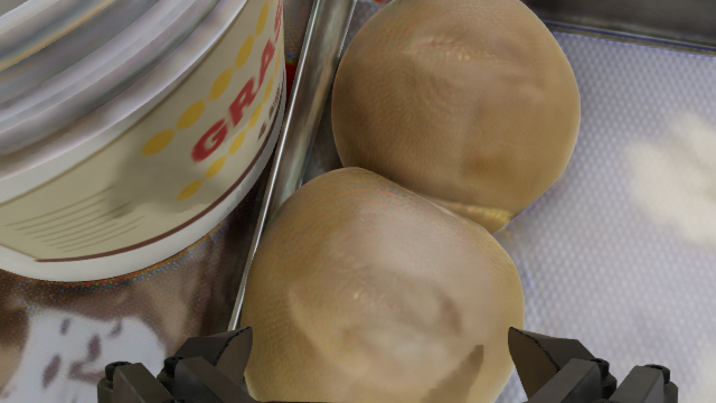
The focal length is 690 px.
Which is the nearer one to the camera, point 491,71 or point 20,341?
point 491,71

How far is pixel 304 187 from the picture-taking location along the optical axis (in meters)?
0.279

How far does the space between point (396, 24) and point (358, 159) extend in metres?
0.057

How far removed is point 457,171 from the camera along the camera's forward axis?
0.855ft

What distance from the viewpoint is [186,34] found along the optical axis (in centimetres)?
17.6

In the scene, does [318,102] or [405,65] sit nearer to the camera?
[405,65]

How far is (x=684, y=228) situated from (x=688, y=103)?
6.2cm

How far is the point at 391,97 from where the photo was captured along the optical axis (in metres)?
0.267

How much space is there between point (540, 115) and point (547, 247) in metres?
0.064

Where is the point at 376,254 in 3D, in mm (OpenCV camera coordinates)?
(6, 18, 241)

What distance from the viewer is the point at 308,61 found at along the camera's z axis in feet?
0.984

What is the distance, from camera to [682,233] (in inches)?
12.01

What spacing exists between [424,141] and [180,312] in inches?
5.07

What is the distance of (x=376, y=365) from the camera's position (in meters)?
0.228

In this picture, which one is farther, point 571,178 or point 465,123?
point 571,178

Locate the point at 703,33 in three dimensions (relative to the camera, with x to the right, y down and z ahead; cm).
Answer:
(16.3, -8.0, 32.8)

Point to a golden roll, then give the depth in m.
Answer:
(506, 116), 0.262 m

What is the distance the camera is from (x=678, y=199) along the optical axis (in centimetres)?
31.0
